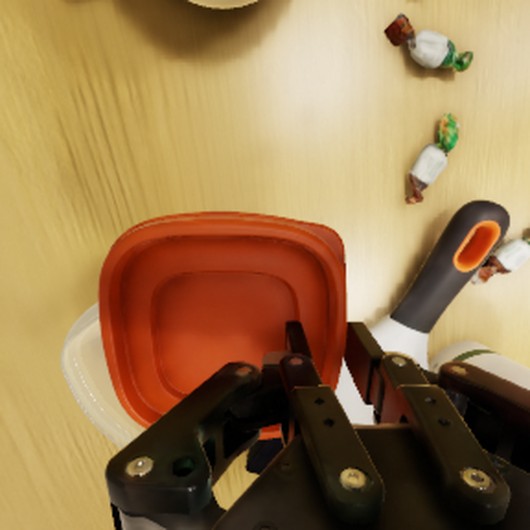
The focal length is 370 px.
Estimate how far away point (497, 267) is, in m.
0.283
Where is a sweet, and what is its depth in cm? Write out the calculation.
Position in the image: (433, 45)
Edge pixels: (388, 26), (467, 69)
Span in pixels = sqrt((467 - 388)**2 + (69 - 26)**2) = 90 px
True span ~ 5.7 cm
Depth = focal length * true span / span in pixels = 370 * 5.7 / 90 = 23.4 cm
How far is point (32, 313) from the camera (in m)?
0.302
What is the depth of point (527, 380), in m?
0.240
